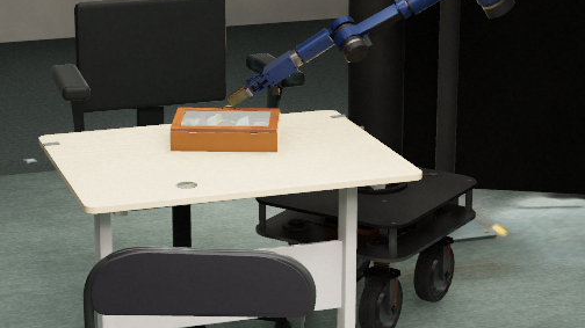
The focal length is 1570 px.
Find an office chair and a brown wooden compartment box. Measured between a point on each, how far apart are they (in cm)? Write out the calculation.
Office chair: at (121, 71), depth ~ 443.4 cm
Brown wooden compartment box: at (233, 128), depth ~ 381.0 cm
Offset in the image plane ~ 35.1 cm
Depth offset = 443.4 - 381.0 = 62.4 cm
Distance = sqrt(offset in the image plane**2 + depth offset**2) = sqrt(35.1**2 + 62.4**2) = 71.6 cm
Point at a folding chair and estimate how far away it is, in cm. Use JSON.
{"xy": [231, 294], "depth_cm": 290.2}
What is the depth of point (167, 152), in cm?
382.6
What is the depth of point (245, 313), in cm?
291.0
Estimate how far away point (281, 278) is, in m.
2.889
